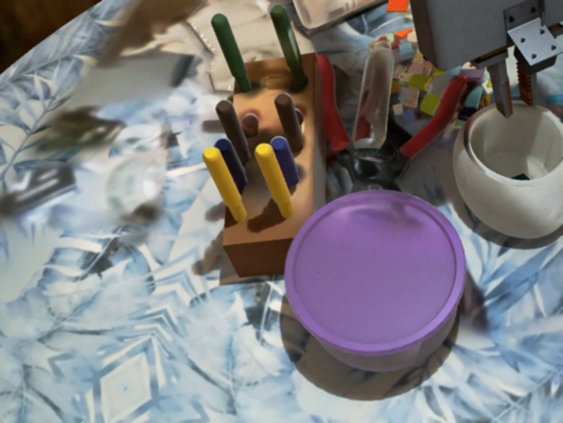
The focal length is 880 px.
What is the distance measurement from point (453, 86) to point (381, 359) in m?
0.300

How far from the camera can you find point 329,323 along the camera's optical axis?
71.4 centimetres

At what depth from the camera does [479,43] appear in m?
0.656

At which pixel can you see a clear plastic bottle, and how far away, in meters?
(375,69), 0.881 meters

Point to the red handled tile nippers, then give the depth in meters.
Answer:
[368, 170], 0.841 meters

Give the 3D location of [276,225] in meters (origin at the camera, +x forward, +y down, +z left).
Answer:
(0.773, 0.012, 0.004)

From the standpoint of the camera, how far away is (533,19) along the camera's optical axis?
2.153ft

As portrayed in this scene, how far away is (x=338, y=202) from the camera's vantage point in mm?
766

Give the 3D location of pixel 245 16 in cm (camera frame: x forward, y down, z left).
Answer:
(96.6, -21.4, 3.9)

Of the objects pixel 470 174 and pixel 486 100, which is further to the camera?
pixel 486 100

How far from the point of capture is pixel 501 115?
2.562ft

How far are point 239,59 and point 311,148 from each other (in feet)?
0.348

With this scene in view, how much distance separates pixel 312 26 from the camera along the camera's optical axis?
0.944 m

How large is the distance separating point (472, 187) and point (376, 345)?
0.552 feet

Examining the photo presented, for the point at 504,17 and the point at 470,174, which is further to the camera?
the point at 470,174

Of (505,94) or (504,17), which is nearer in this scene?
(504,17)

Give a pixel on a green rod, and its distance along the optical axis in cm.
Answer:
(279, 13), 75.3 cm

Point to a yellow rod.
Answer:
(272, 175)

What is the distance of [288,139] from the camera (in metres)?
0.782

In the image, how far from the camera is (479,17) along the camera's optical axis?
0.643 meters

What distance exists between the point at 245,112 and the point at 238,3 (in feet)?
0.641
